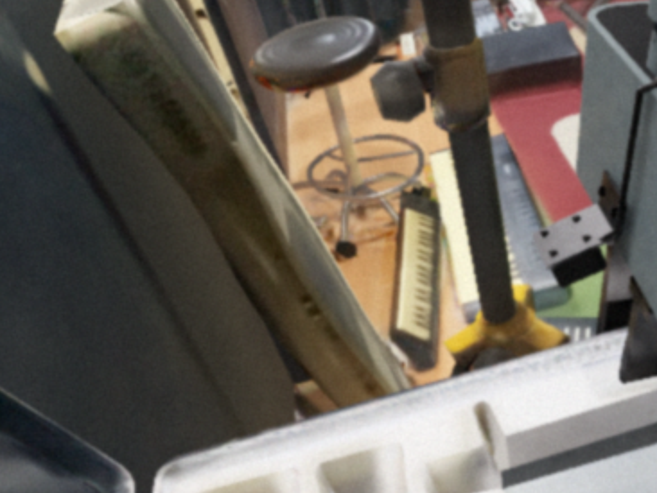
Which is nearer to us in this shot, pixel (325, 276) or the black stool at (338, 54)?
Of the two, pixel (325, 276) and the black stool at (338, 54), the one nearest the camera is pixel (325, 276).
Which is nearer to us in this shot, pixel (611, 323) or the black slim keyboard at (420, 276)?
Of the two, pixel (611, 323) and the black slim keyboard at (420, 276), the one nearest the camera is pixel (611, 323).
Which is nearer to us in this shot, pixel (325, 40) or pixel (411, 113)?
Of the two, pixel (325, 40) and pixel (411, 113), the one nearest the camera is pixel (411, 113).
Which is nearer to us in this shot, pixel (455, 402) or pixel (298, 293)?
Of the two, pixel (455, 402) and pixel (298, 293), the one nearest the camera is pixel (455, 402).
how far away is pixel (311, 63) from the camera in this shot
The distance between the camera and pixel (311, 63) comes out to 169.6 centimeters.
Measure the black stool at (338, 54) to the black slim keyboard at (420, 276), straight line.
Going straight from the black stool at (338, 54) to the black slim keyboard at (420, 276) covers 53.8 centimeters.
